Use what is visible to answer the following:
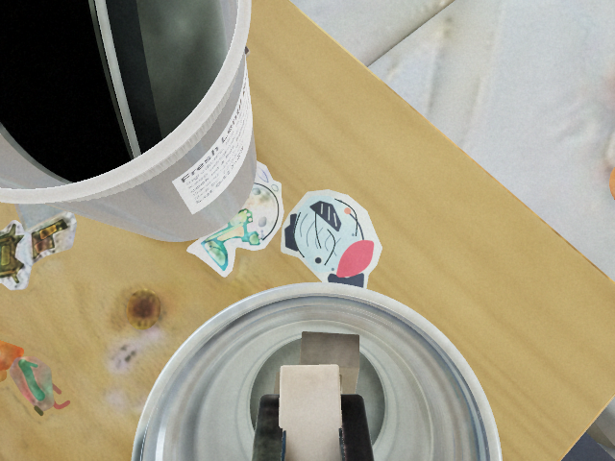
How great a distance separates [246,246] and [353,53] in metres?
0.769

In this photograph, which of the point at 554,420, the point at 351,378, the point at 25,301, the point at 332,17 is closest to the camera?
the point at 351,378

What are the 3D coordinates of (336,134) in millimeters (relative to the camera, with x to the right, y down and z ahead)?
(17, -55, 281)

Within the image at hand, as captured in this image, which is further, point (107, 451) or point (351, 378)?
point (107, 451)

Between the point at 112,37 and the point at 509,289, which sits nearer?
the point at 112,37

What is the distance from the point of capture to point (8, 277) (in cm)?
26.9

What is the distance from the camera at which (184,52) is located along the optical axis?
0.142m

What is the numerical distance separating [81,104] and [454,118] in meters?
0.780

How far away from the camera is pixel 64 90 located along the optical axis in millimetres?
213

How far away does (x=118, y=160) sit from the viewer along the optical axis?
263 mm

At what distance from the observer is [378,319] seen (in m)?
0.156

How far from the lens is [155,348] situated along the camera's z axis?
0.259 meters

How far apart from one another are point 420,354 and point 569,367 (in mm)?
142

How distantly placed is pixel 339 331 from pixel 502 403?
0.330ft

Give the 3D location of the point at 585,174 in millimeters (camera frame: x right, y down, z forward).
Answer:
(484, -98, 851)

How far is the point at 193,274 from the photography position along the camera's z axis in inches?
10.49

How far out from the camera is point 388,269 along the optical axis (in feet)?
0.867
